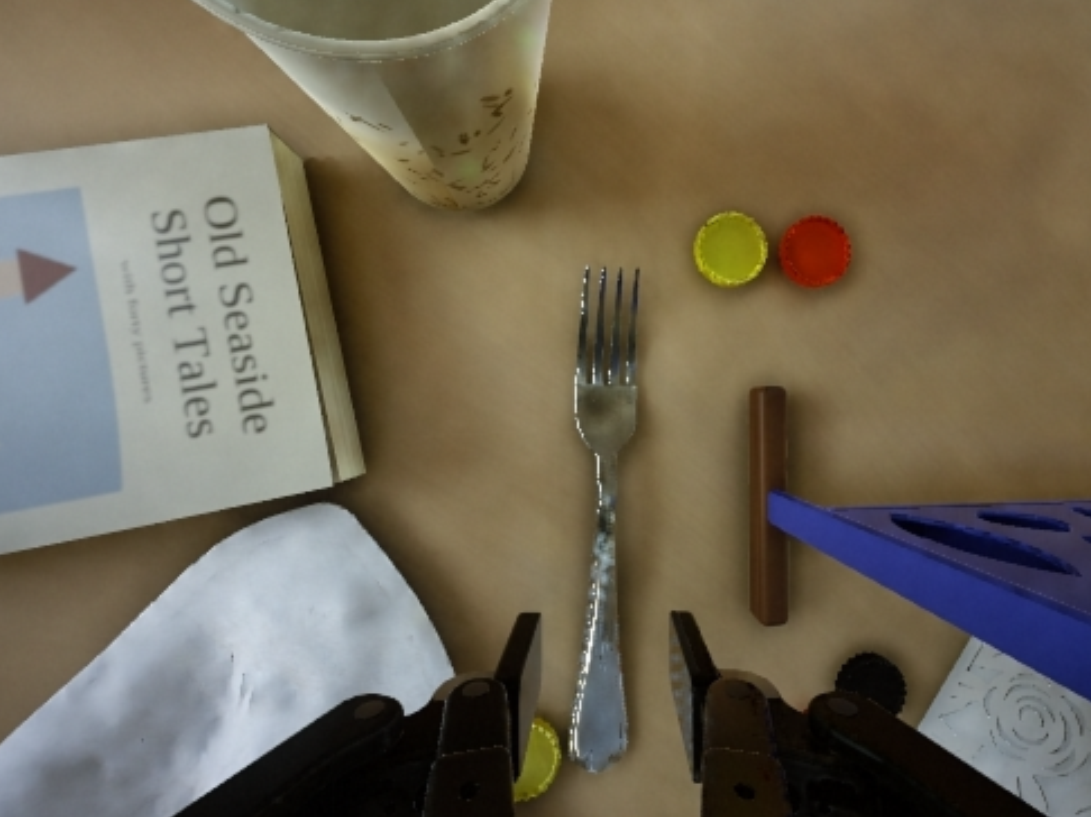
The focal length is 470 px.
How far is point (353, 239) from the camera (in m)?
0.19
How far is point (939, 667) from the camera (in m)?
0.22
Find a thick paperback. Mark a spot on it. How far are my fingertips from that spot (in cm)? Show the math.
Where the fingertips would meet: at (605, 645), depth ≈ 13.8 cm
Thick paperback: at (129, 317), depth ≈ 15.8 cm
Forward = object depth - fingertip depth = 15.8 - 13.8 = 2.0 cm
Right of the fingertips ≈ -16.0 cm
Down from the fingertips ≈ -9.9 cm
Distance = √(forward² + right² + down²) = √(2.0² + (-16.0)² + (-9.9)²) = 18.9 cm
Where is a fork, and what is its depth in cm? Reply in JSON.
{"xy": [607, 407], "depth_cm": 19.9}
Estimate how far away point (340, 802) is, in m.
0.08
